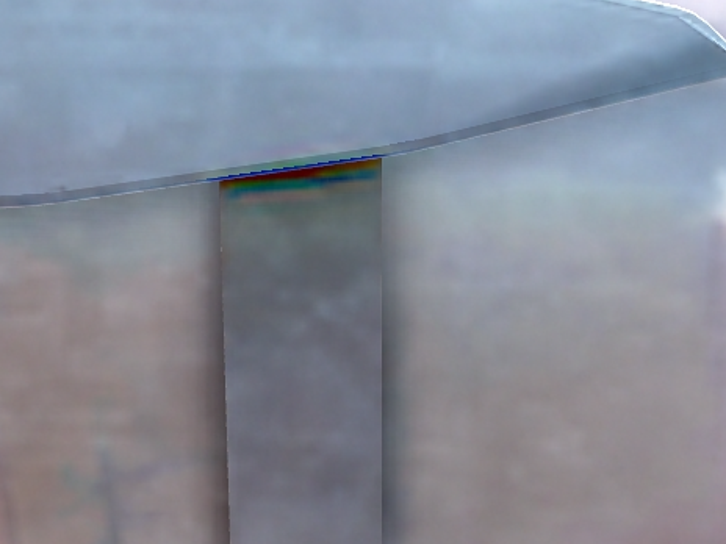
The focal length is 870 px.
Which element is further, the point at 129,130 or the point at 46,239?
the point at 46,239

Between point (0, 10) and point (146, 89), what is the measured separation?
0.03 meters

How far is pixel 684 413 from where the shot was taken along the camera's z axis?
181 millimetres

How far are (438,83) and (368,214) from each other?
3.0 centimetres

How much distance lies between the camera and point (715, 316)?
0.577 ft

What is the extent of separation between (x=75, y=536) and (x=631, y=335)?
0.12 meters

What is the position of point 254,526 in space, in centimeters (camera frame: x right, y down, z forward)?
(-2.2, 5.2, 17.7)

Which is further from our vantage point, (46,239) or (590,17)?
(46,239)

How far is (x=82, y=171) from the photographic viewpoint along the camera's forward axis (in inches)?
5.85

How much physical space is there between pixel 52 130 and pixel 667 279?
0.391 ft

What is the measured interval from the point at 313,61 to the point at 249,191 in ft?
0.10

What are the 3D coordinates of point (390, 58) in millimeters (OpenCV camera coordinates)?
(5, -35, 145)

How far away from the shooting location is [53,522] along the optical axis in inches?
7.31

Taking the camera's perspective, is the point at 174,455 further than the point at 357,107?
Yes

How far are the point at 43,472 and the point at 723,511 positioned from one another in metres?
0.14

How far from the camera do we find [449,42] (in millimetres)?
144

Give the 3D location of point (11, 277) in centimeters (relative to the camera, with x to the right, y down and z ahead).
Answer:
(-6.9, 0.1, 17.4)

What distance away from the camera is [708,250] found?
0.17m

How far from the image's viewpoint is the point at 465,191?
170 mm

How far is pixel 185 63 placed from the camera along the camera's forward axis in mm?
145

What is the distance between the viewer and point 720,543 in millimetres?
188
